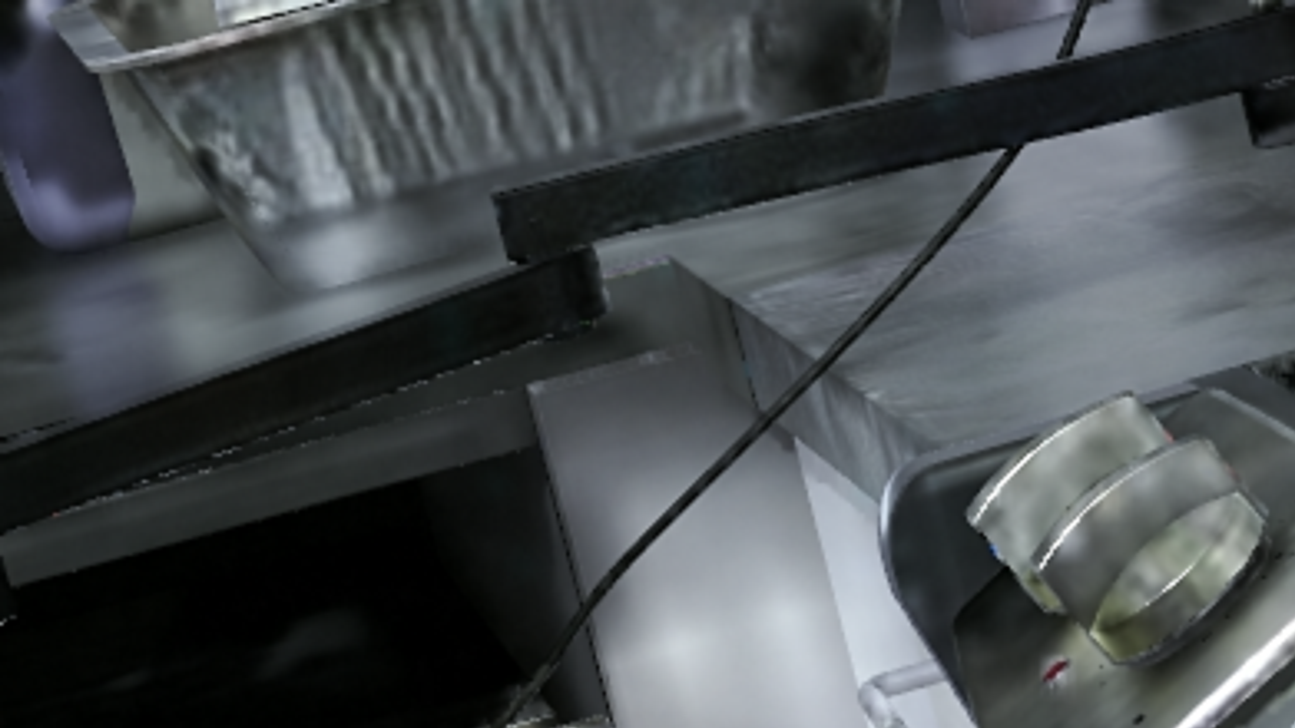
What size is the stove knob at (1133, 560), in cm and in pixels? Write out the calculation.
True span ≈ 5.4 cm
Edges: (1068, 615), (1238, 473)
Span in the image = √((1238 − 1068)² + (615 − 473)²) = 222 px
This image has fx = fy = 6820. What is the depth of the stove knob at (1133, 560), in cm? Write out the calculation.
Depth = focal length × true span ÷ span in the image = 6820 × 5.4 ÷ 222 = 165.9 cm
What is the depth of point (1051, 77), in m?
2.02
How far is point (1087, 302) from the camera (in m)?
2.03
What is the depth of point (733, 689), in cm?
233.1
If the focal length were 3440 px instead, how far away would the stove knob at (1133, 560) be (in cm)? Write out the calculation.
Depth = focal length × true span ÷ span in the image = 3440 × 5.4 ÷ 222 = 83.7 cm
